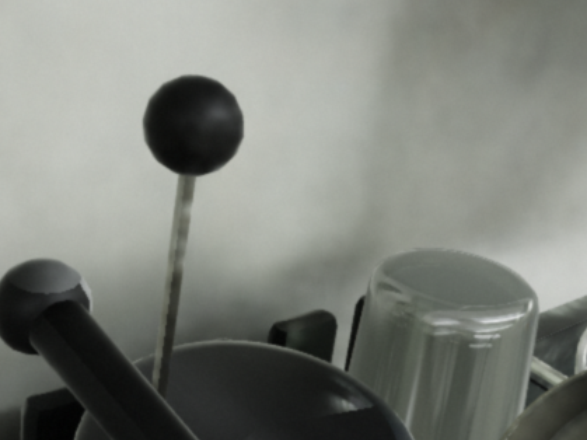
Input: Say the depth of the surface at 199,187.
Output: Approximately 27.6 centimetres
Input: Would the surface at 558,101 be more than 91 centimetres from the camera in this shot?
Output: Nope
Input: What is the true 3D distance from the surface at 427,41 to the surface at 364,390?
Output: Approximately 15.8 centimetres
Input: Please tell me the depth of the surface at 216,304 as seen from the camera.
Output: Approximately 30.6 centimetres
Input: the surface at 364,390 further from lens than the surface at 250,119
Output: Nope
